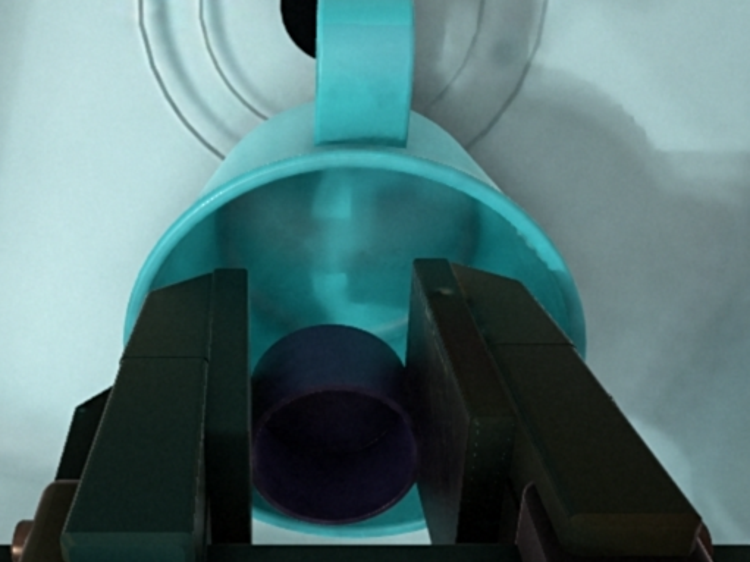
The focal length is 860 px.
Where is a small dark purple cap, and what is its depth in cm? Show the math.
Pixel: (345, 464)
Endpoints: (336, 324), (336, 525)
Span in the image = 525 - 324 = 201 px
True span ~ 2.6 cm
Depth = focal length * true span / span in the image = 860 * 2.6 / 201 = 11.1 cm
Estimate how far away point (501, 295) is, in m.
0.100
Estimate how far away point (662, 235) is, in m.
0.158
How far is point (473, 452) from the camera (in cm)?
8.3
